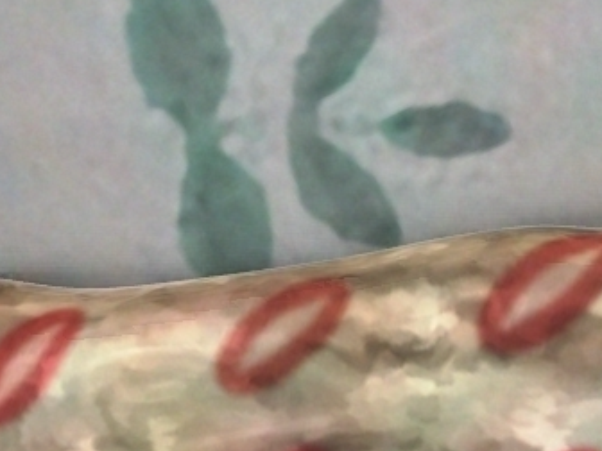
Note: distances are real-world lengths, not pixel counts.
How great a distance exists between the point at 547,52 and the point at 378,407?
62 millimetres

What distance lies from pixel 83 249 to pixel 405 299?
0.195 ft

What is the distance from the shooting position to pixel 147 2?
19.0cm

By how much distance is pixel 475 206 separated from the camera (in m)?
0.194

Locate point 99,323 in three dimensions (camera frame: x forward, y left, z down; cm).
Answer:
(17.4, 2.9, 1.4)

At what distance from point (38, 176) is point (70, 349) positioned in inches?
1.46

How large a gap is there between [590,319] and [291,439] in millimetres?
46

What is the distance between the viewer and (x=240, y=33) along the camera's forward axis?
0.190 m

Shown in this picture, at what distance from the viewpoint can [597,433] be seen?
0.551 ft

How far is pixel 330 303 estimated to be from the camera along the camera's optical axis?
0.172m

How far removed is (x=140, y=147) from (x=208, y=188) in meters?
0.013

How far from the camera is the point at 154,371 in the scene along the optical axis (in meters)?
0.172

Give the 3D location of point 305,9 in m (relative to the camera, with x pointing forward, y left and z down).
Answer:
(0.188, -0.001, -0.033)

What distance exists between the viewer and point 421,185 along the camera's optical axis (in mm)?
194

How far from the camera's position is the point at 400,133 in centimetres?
19.2

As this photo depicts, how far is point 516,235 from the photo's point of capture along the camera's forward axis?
0.566ft

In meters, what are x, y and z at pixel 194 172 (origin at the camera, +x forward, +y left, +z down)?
(0.196, 0.017, -0.008)
